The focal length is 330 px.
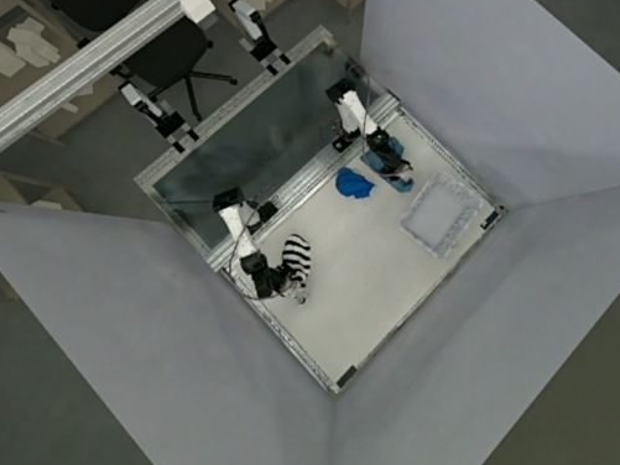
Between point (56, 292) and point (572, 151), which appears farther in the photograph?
point (572, 151)

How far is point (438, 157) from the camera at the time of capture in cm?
157.5

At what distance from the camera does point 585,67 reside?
696 mm

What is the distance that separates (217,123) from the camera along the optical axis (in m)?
1.69

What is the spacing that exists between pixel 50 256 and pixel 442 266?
1.40 m

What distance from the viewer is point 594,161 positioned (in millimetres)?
903

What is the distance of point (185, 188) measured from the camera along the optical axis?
168.3cm

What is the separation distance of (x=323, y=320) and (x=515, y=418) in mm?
1003

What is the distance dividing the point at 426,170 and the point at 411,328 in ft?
2.45

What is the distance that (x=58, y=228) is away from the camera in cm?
98.9

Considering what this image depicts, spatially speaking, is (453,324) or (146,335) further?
(453,324)

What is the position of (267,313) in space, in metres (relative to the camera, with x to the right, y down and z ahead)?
(-0.178, 0.361, 1.634)

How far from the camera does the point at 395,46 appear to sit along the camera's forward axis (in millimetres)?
1277

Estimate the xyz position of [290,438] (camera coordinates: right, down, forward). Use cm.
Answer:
(-4.7, 60.7, 111.4)

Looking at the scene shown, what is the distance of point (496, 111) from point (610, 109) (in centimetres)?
39.0

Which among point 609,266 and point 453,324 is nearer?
point 609,266

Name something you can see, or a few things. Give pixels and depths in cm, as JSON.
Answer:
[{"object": "blue cloth", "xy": [354, 186], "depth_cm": 150.2}, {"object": "white plastic basket", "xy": [423, 225], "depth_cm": 156.6}]

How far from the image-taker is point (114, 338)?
855 millimetres
